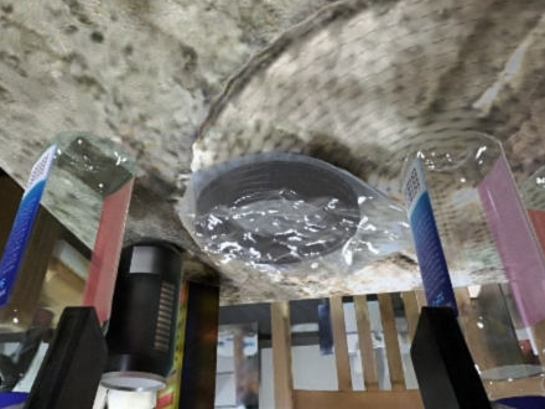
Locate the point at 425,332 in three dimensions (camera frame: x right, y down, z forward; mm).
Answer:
(39, 32, 124)

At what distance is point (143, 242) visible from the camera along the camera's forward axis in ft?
1.444

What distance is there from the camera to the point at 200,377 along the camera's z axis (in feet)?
1.592

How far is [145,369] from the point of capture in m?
0.386

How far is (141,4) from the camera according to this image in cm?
23.1

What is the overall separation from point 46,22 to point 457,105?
0.800 ft

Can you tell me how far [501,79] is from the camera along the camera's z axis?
0.907ft

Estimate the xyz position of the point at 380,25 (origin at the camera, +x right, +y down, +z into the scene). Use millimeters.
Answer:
(56, -94, 241)

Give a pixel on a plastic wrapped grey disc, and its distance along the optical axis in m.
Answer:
[315,216], 0.345 m

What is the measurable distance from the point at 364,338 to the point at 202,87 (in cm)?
70.3

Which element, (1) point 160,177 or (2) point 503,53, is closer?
(2) point 503,53

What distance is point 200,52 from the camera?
25.8 cm

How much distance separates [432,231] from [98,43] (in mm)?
218

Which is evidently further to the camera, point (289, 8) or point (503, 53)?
point (503, 53)

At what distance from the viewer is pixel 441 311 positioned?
123mm

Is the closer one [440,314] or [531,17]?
[440,314]

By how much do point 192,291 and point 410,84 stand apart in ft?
1.125

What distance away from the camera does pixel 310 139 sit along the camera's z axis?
0.318 m
